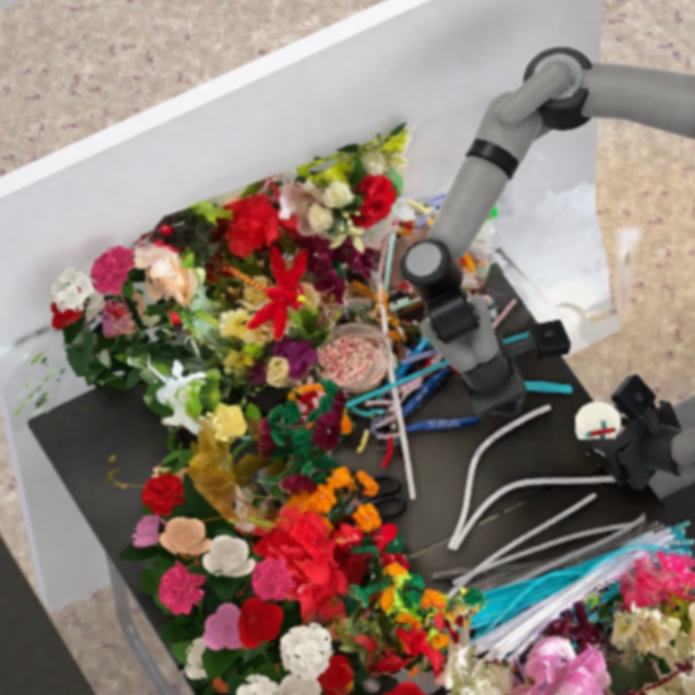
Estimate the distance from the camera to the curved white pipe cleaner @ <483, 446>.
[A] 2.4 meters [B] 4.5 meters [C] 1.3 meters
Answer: [B]
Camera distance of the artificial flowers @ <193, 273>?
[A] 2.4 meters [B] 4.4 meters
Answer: [B]
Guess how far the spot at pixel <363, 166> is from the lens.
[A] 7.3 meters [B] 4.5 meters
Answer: [B]
